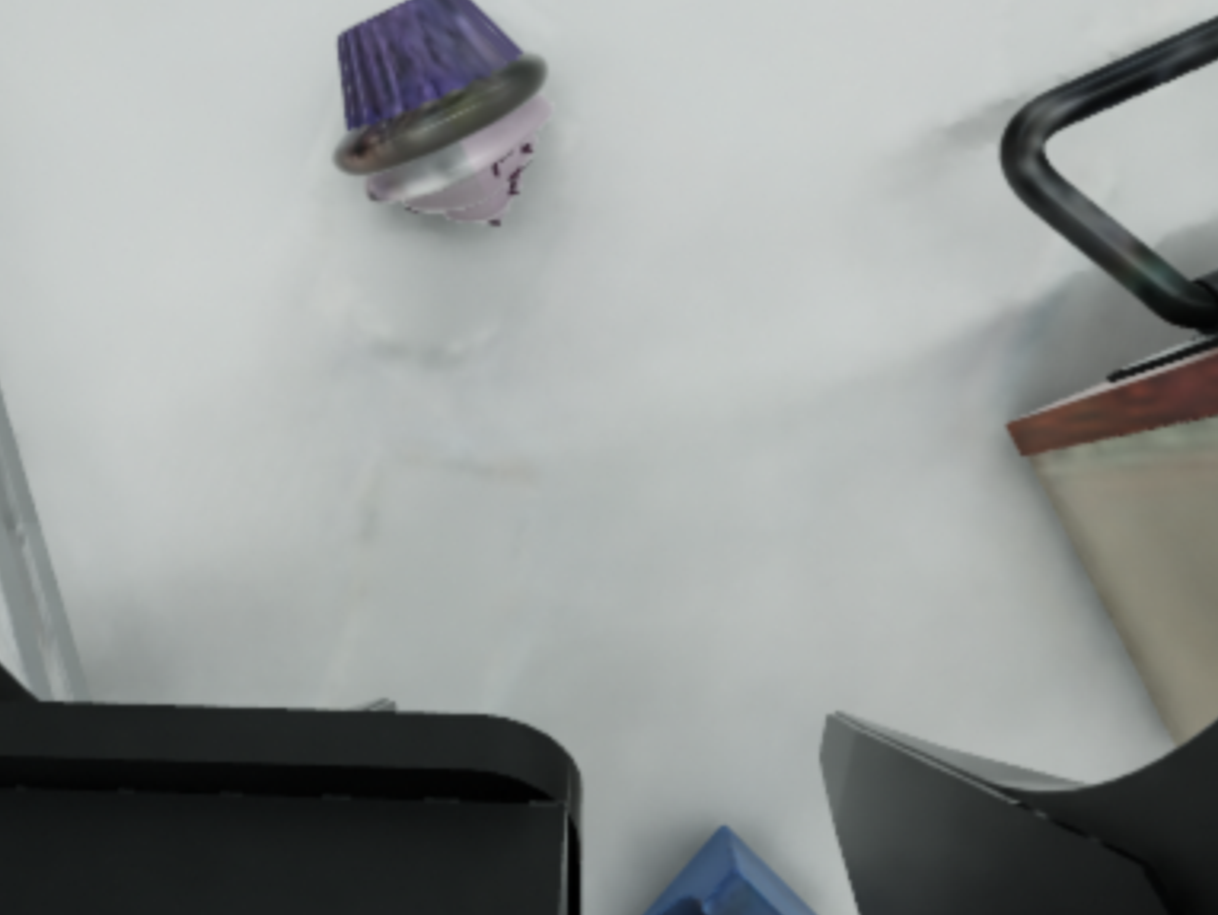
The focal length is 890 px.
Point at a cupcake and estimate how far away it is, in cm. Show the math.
Pixel: (467, 125)
Edges: (341, 97), (554, 109)
Span in pixels = √((554 - 341)² + (109 - 97)²) = 213 px
Real span ≈ 4.7 cm
Distance = focal length × real span / span in pixels = 890 × 4.7 / 213 = 19.6 cm
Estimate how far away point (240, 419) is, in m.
0.22
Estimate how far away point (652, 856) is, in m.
0.20
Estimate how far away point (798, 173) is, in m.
0.23
